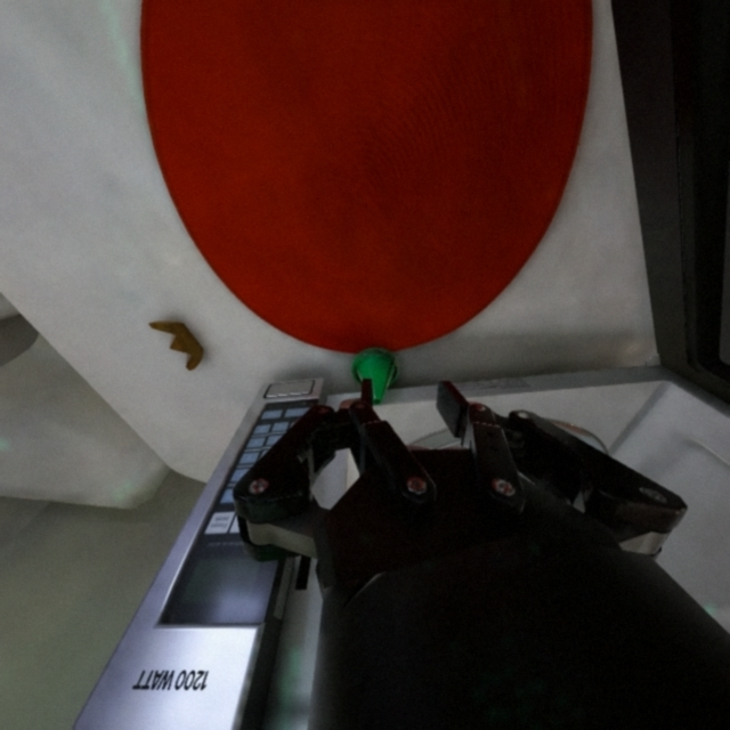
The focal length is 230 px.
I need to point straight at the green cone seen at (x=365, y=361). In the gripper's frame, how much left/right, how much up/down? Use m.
left 0.030 / down 0.028
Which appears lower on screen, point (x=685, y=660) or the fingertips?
point (x=685, y=660)
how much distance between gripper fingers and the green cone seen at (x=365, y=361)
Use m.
0.158
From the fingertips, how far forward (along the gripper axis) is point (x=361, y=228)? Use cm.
11.8
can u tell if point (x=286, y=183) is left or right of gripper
left
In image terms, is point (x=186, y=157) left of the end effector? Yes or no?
yes
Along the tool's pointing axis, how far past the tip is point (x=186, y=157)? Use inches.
4.0
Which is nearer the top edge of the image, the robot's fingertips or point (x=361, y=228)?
point (x=361, y=228)
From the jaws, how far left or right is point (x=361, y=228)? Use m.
left 0.035
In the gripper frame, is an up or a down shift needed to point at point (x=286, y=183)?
up
